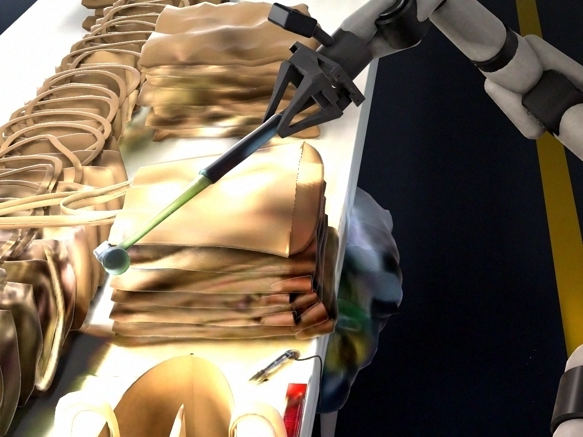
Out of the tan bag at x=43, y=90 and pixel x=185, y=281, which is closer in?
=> Pixel x=185, y=281
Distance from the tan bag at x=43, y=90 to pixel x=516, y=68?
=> Around 151 centimetres
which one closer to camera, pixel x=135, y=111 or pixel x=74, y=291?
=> Pixel x=74, y=291
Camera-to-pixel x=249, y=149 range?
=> Around 124 centimetres
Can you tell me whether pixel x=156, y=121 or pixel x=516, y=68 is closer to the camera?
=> Pixel x=516, y=68
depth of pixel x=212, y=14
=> Around 272 centimetres
